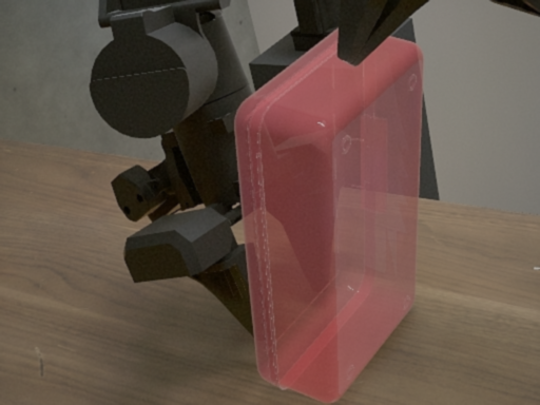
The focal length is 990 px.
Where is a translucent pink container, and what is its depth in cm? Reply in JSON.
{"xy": [304, 170], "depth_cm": 50.1}
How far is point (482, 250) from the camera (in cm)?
71.2
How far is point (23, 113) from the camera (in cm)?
142.5
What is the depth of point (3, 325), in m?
0.763
